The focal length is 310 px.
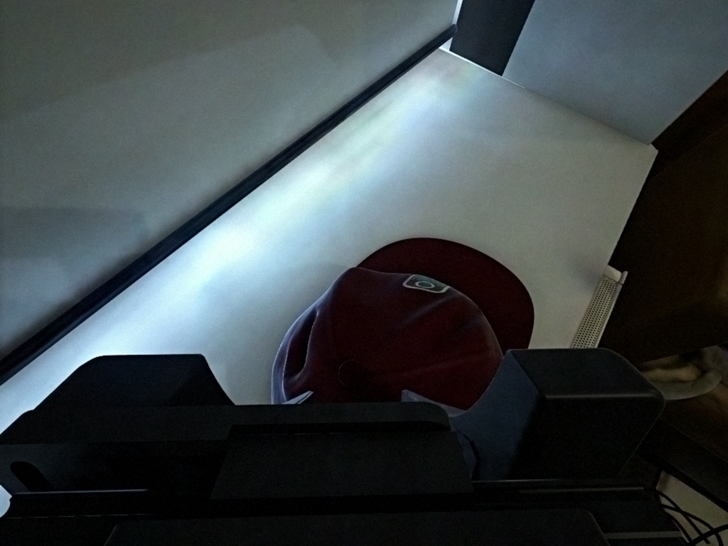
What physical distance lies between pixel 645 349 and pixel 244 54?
2.802 feet

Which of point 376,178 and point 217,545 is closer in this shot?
point 217,545

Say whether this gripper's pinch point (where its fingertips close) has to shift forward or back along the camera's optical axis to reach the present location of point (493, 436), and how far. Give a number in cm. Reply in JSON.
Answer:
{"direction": "back", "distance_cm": 9.7}

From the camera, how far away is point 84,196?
0.749ft

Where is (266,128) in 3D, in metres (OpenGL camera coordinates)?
(-0.104, 0.155, -0.331)

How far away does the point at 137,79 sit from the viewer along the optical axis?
212mm

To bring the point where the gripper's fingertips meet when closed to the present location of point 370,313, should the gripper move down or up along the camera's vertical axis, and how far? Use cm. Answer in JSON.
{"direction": "up", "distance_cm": 3.5}

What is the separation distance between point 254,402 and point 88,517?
0.277 metres

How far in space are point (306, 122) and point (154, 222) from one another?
20.5 centimetres

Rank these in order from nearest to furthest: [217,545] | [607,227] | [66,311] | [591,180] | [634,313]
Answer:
[217,545] → [66,311] → [607,227] → [591,180] → [634,313]

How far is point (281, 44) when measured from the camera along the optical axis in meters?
0.286

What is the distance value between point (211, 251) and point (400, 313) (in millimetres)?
251

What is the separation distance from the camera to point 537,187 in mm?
433

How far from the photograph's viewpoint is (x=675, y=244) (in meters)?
0.645

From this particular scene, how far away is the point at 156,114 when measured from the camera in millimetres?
235

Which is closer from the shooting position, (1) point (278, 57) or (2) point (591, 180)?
(1) point (278, 57)

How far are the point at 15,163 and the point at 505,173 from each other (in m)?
0.491

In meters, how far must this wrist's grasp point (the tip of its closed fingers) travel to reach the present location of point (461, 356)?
0.068

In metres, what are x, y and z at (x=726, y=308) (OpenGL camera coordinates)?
(0.566, -0.056, -0.484)

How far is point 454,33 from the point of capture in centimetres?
52.9

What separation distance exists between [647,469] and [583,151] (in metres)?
1.108

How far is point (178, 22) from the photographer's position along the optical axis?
0.696 ft

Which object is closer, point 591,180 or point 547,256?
point 547,256

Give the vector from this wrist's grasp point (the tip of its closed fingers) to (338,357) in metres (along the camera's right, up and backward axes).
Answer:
(-0.012, 0.013, -0.025)

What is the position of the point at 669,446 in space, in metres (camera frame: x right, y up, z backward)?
(0.822, -0.466, -0.832)

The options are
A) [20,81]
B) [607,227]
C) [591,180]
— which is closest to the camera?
[20,81]

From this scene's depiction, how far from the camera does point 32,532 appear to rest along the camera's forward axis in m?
0.035
